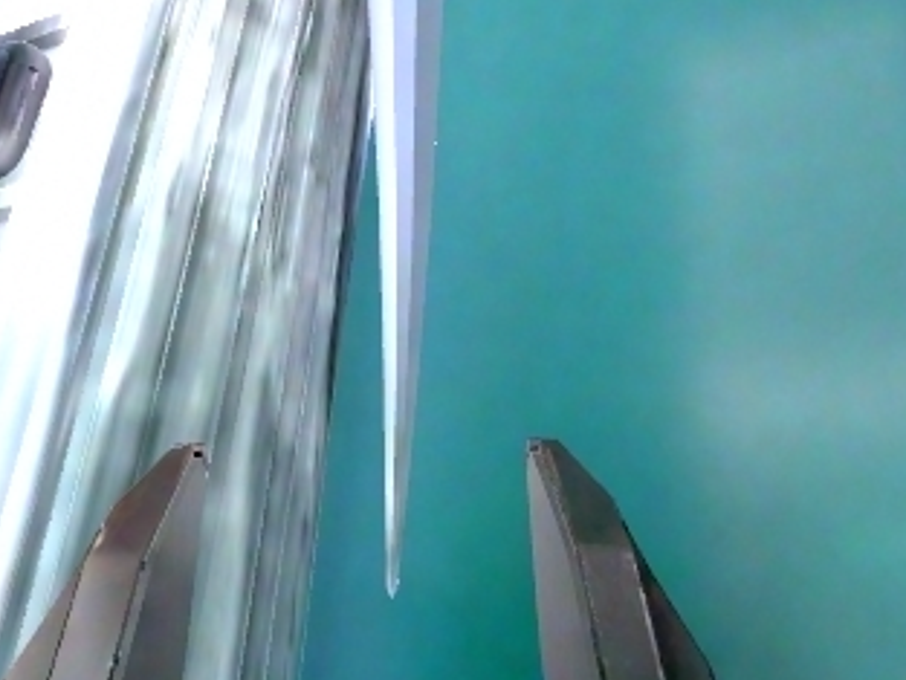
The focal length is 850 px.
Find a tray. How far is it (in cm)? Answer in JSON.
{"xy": [209, 7], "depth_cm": 26.3}
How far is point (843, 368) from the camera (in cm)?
21.1
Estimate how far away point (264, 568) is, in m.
0.251
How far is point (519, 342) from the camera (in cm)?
25.9
